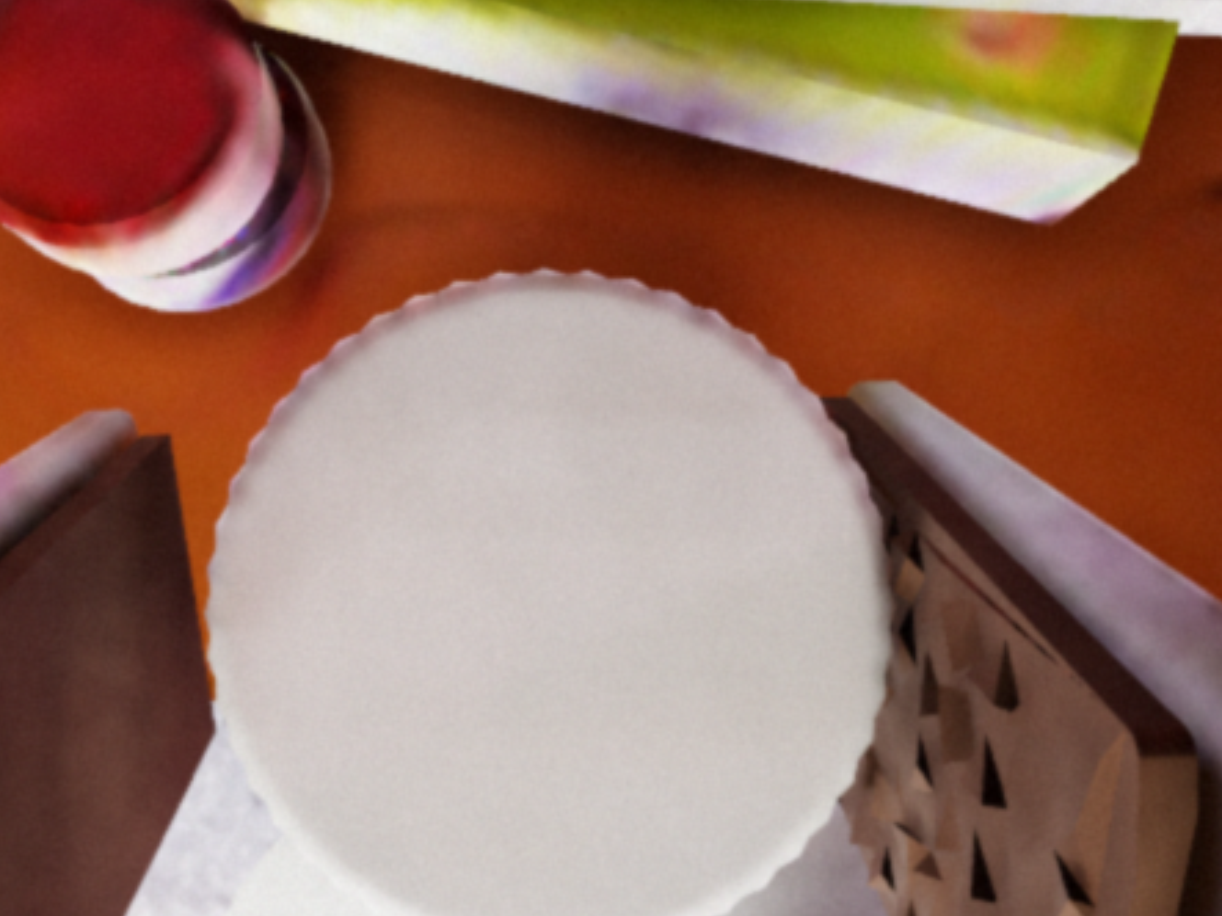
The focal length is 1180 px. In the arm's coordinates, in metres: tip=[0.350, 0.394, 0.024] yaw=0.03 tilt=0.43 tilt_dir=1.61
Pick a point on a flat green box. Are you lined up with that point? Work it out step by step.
Flat green box: pixel (930, 131)
Going straight down, the gripper lands at: (508, 579)
Offset right in the image ~ 0.042 m
Offset up in the image ~ 0.043 m
Image right, in the arm's axes = (cos(yaw), sin(yaw)) = (cos(0.03), sin(0.03)) = (1.000, 0.030)
Image up, in the arm's axes = (-sin(yaw), cos(yaw)) = (-0.030, 1.000)
Move = offset right * image right + offset up * image up = 0.042 * (1.000, 0.030) + 0.043 * (-0.030, 1.000) = (0.041, 0.044) m
Goal = tip + move = (0.350, 0.394) + (0.041, 0.044) = (0.391, 0.438) m
Length of the move = sqrt(0.041**2 + 0.044**2) = 0.060 m
Lined up (within 0.02 m)? 0.060 >= 0.02, so no
